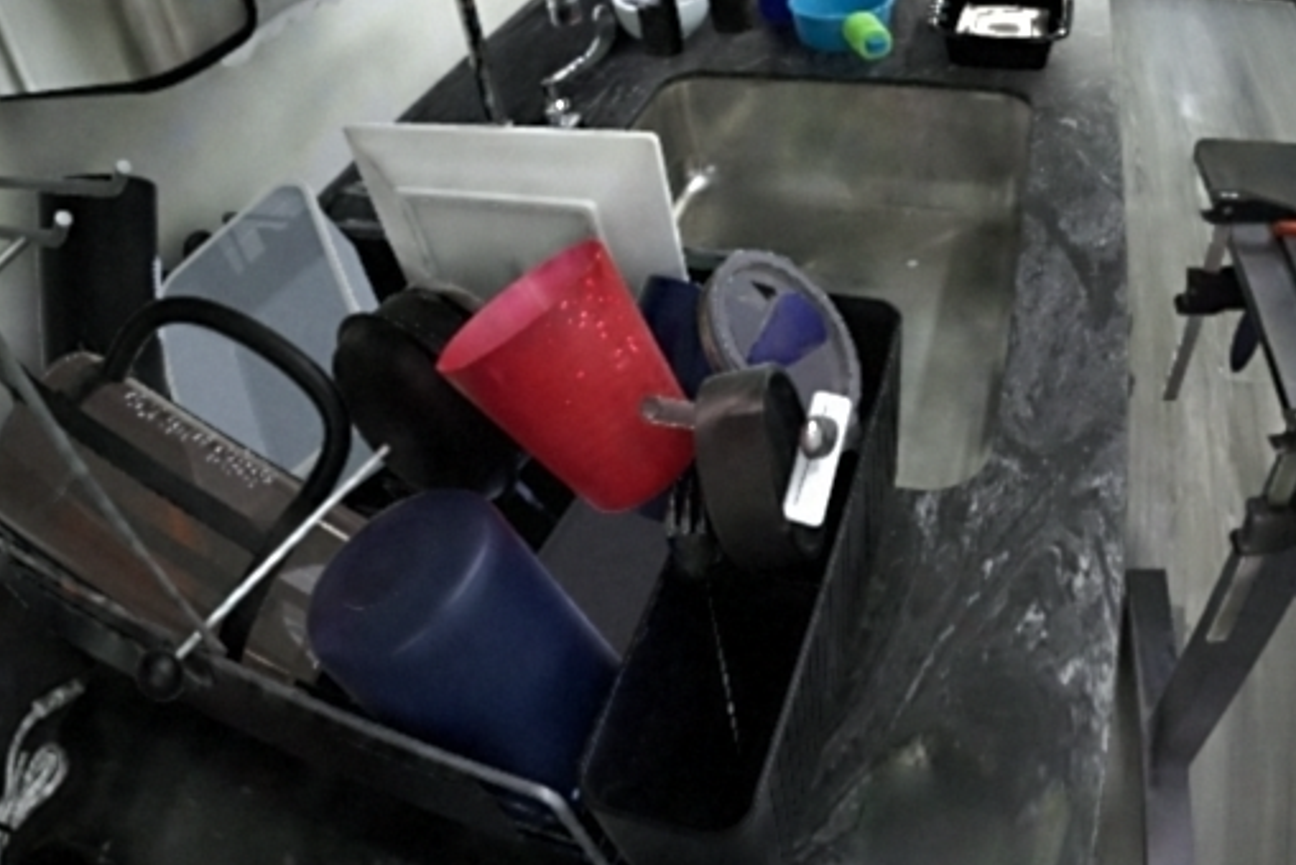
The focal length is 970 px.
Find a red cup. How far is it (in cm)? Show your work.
Location: (570, 353)
Edges: (525, 447), (646, 326)
Size in pixels = √((646 - 525)² + (447 - 326)²) = 171 px
Real size ≈ 6.4 cm
Depth = focal length × real size / size in pixels = 970 × 6.4 / 171 = 36.3 cm
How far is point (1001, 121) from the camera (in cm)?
97.2
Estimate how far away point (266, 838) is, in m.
0.422
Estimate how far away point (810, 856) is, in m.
0.401
